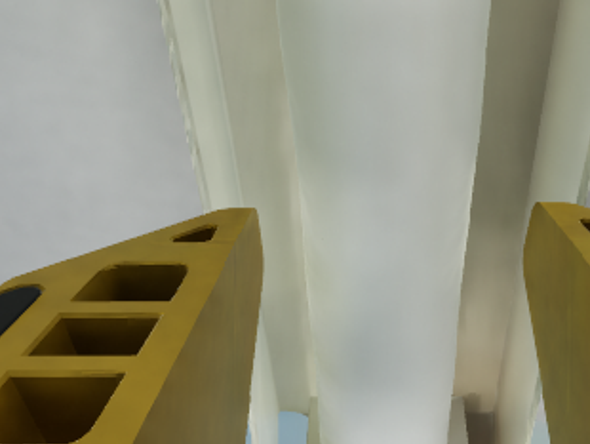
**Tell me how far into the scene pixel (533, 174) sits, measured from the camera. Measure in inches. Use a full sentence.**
Along the camera's viewing axis, pixel (533, 174) is 7.9 inches out.

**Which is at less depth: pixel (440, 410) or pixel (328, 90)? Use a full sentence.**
Pixel (440, 410) and pixel (328, 90) differ in depth, and the closer of them is pixel (328, 90).

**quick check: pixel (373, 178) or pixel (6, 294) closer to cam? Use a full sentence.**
Looking at pixel (373, 178) and pixel (6, 294), what sits nearer the lens is pixel (6, 294).

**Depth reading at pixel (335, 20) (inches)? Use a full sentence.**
Pixel (335, 20) lies at roughly 4.7 inches from the camera.

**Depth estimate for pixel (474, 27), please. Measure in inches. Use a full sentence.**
Relative to the camera, pixel (474, 27) sits at a depth of 4.9 inches.

